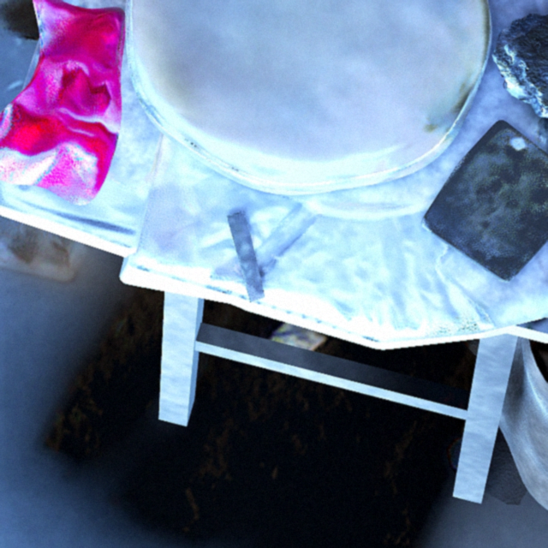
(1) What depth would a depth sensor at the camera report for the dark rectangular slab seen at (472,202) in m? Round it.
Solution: 1.8
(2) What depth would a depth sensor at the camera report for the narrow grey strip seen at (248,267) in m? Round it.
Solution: 1.8
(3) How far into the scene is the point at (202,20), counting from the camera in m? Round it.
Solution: 1.9
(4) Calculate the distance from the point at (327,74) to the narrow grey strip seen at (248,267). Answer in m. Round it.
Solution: 0.2
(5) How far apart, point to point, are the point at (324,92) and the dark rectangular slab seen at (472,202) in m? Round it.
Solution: 0.2
